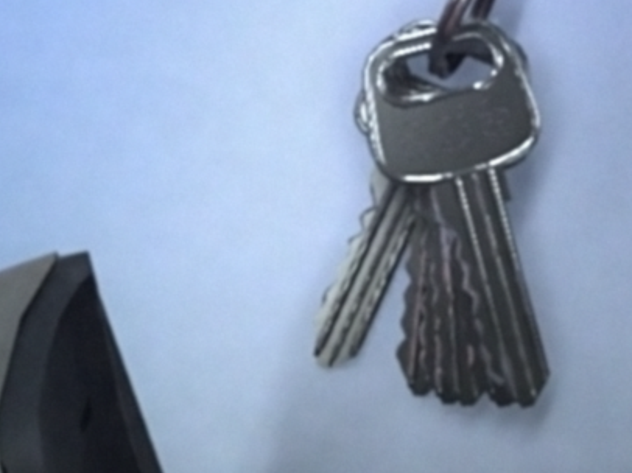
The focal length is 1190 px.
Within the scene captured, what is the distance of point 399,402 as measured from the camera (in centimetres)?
16.6

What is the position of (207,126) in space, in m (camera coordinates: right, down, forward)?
(-0.016, -0.016, 0.177)

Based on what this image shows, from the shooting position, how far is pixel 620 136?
0.553ft

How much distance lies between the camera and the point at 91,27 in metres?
0.18

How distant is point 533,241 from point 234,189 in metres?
0.04

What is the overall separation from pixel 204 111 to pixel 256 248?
0.87 inches

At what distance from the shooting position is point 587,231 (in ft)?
0.55

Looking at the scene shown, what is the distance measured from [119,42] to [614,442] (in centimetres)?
9.3

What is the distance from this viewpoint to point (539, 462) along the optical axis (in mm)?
162

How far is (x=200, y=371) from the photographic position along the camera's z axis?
6.70 inches

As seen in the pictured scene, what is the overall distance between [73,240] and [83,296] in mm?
79

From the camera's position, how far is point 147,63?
18.0 centimetres

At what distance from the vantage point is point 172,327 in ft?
0.56

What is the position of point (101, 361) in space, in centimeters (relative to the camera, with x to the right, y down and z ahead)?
(-1.8, 1.1, 10.4)

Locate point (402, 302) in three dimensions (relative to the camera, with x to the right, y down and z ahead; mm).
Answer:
(12, 9, 168)

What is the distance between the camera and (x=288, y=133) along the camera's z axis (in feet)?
0.57

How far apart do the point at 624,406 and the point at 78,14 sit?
99 mm
